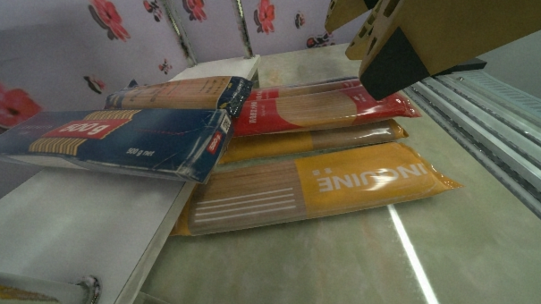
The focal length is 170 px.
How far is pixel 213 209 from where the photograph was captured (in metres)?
0.18

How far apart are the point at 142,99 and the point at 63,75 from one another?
28.4 cm

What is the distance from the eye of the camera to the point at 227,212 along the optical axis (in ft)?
0.58

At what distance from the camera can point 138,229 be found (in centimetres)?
11.6

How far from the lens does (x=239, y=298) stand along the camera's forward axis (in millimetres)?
144

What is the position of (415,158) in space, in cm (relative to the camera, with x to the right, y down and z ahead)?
(15.8, 0.7, 18.1)

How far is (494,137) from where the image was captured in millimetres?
226

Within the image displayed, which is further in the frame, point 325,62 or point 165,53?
point 165,53

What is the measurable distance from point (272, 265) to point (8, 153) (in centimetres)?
27.7

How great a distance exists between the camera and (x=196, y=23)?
0.69 meters

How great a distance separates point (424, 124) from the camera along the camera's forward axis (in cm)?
26.1

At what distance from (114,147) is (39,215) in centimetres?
8.8

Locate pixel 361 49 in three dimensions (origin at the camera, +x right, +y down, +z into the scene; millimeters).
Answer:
(104, -116, 188)

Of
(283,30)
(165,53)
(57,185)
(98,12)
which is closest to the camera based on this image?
(57,185)

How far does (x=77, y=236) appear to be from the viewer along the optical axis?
0.393 ft

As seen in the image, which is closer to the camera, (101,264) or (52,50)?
(101,264)

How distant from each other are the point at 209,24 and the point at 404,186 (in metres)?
0.86
